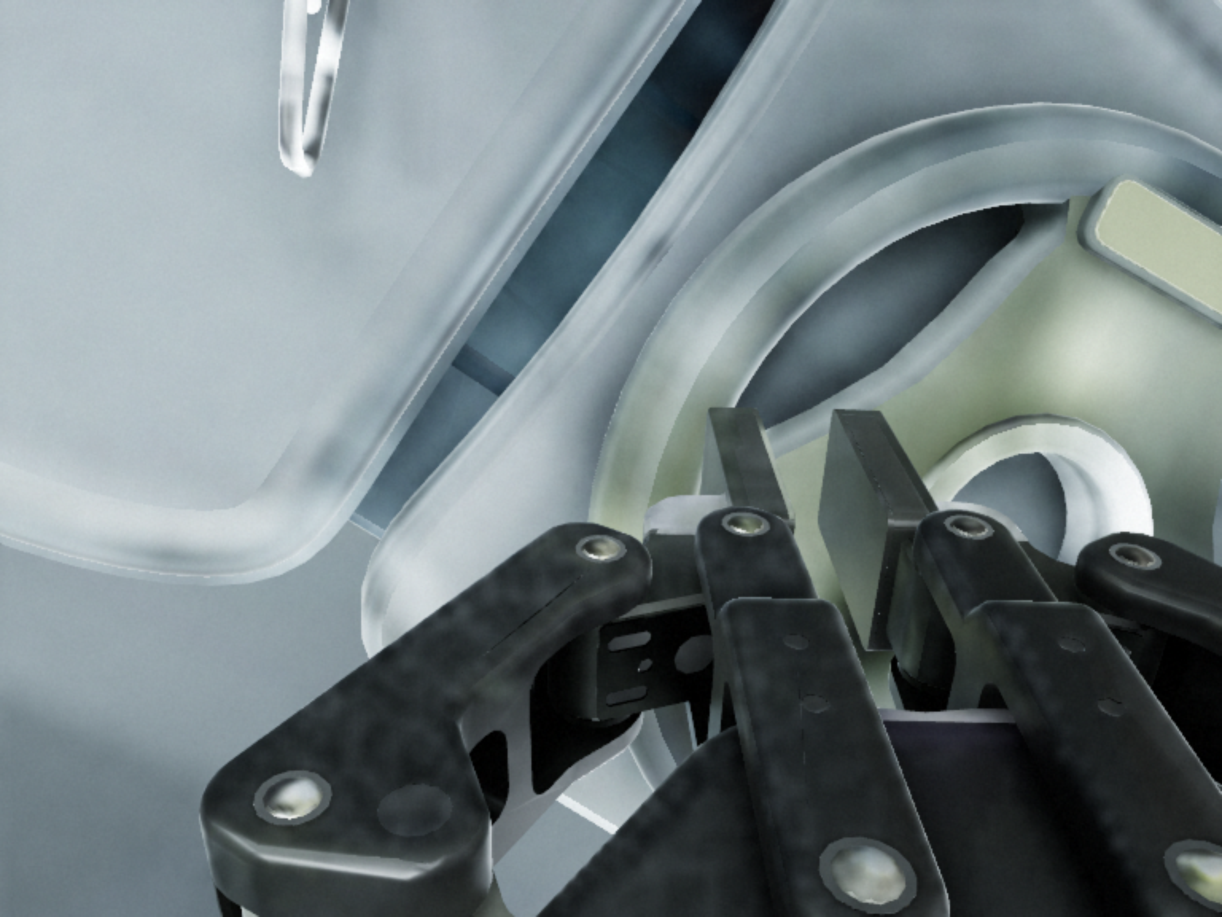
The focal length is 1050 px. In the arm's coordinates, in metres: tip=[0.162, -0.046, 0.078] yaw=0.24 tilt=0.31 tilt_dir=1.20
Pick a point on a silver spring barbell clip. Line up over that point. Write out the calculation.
Silver spring barbell clip: at (331, 37)
Spot straight below the gripper: (702, 413)
Gap right in the image ≈ -0.074 m
Gap up in the image ≈ 0.069 m
Image right, in the arm's axes = (cos(yaw), sin(yaw)) = (cos(0.24), sin(0.24)) = (0.971, 0.238)
Image up, in the arm's axes = (-sin(yaw), cos(yaw)) = (-0.238, 0.971)
Move = gap right · image right + gap up · image up = -0.074 · (0.971, 0.238) + 0.069 · (-0.238, 0.971) = (-0.088, 0.049) m
New position = tip + move = (0.162, -0.046) + (-0.088, 0.049) = (0.074, 0.003) m
Distance to move = √((-0.088)² + 0.049²) = 0.101 m
Already lined up (within 0.02 m)? 0.101 ≥ 0.02, so no
